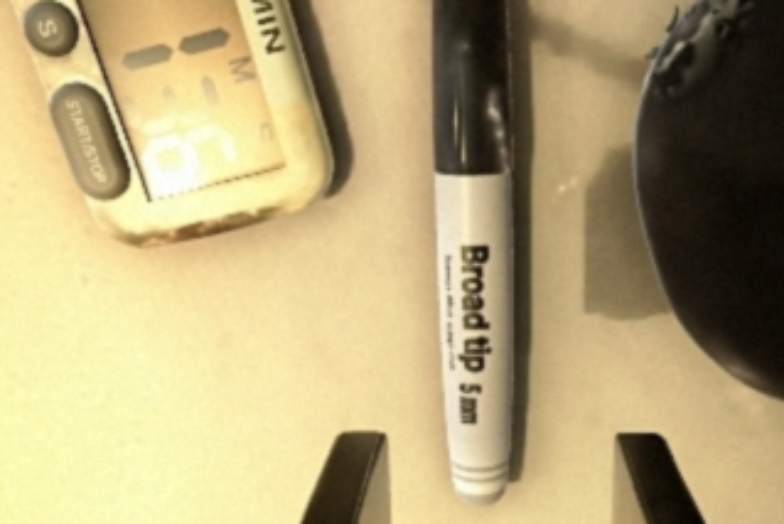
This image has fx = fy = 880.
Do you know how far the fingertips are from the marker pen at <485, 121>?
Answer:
9.7 cm.
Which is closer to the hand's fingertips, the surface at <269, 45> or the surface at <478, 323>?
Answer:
The surface at <478, 323>.
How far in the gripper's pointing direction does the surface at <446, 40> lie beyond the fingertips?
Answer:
8.4 cm.
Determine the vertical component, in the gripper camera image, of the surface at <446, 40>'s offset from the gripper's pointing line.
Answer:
Up 6.8 cm.
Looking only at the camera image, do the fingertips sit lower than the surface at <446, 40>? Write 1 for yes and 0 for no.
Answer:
1.
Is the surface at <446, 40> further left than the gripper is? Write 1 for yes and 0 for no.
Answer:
1
